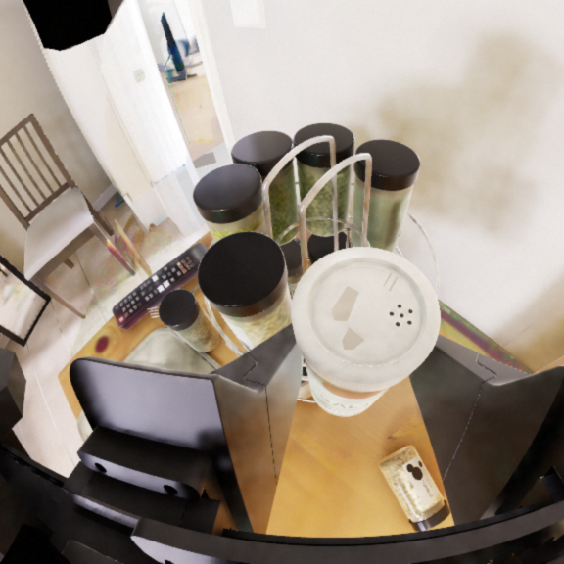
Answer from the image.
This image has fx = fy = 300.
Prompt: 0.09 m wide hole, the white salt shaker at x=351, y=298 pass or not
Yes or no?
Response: Yes.

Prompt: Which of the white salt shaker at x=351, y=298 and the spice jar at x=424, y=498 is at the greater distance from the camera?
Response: spice jar

